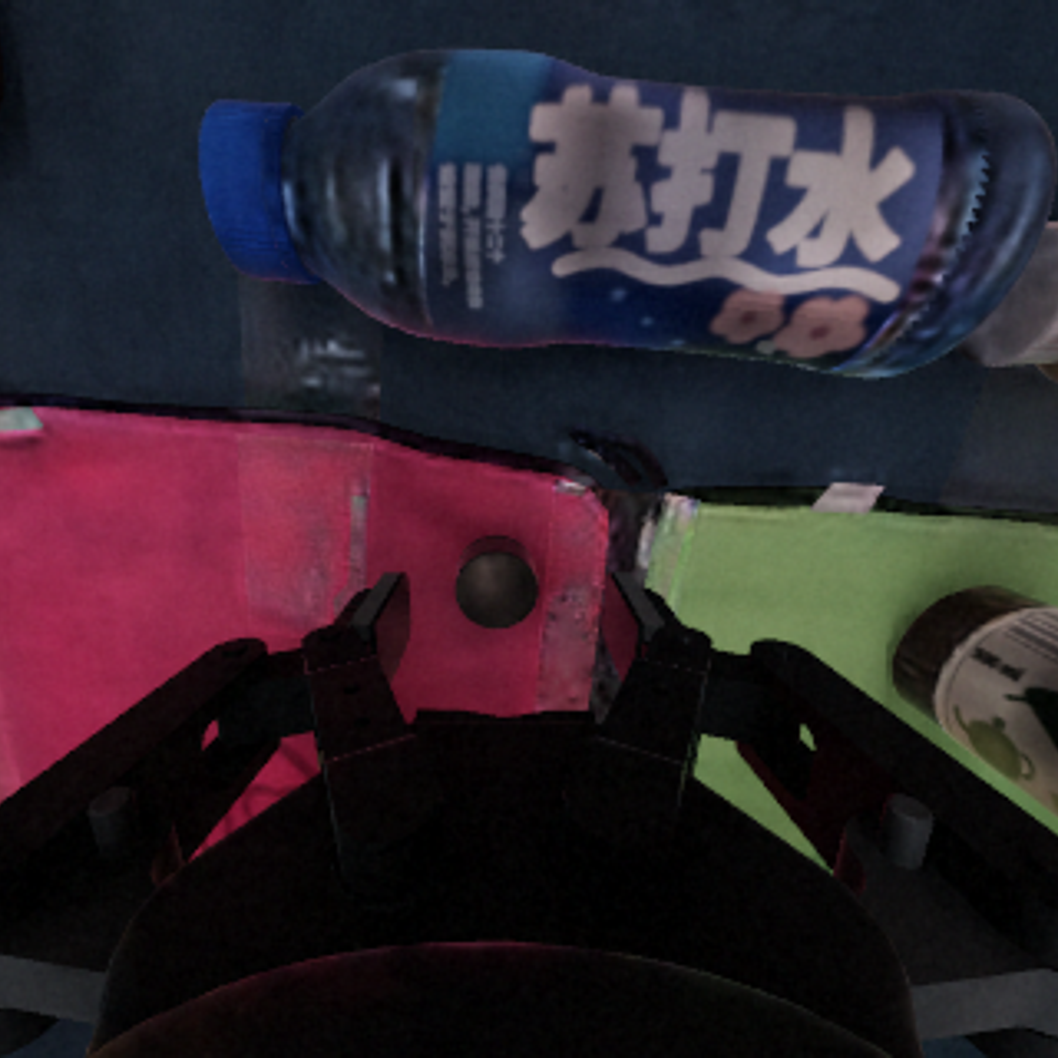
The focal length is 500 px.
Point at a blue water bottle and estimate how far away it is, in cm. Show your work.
Pixel: (867, 246)
Edge pixels: (281, 180), (1037, 242)
Apparent span = √((1037 − 281)² + (242 − 180)²) = 759 px
Actual span ≈ 18.0 cm
Distance = focal length × actual span / apparent span = 500 × 18.0 / 759 = 11.9 cm
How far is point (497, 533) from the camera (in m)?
0.206
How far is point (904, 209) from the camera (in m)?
0.116
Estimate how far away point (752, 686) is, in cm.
10.0
